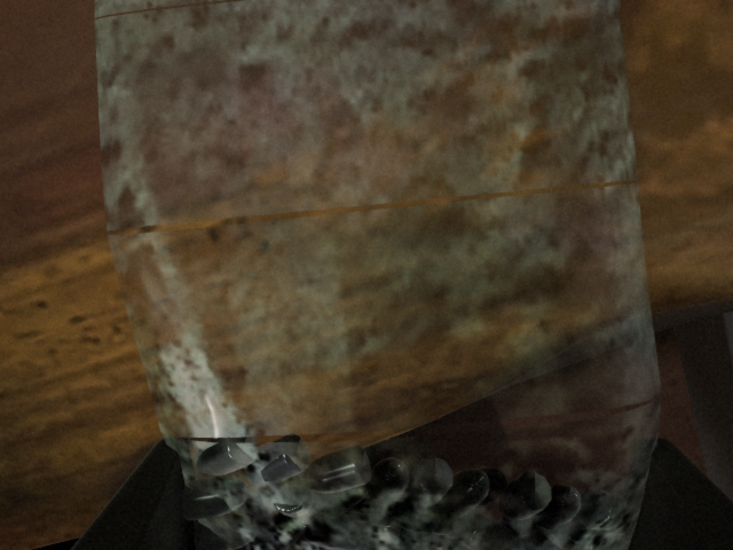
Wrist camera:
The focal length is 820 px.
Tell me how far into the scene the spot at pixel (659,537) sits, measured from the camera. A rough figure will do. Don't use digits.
Nine centimetres.
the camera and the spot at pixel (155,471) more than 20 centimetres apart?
Nope.
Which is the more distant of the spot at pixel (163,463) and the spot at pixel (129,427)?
The spot at pixel (129,427).
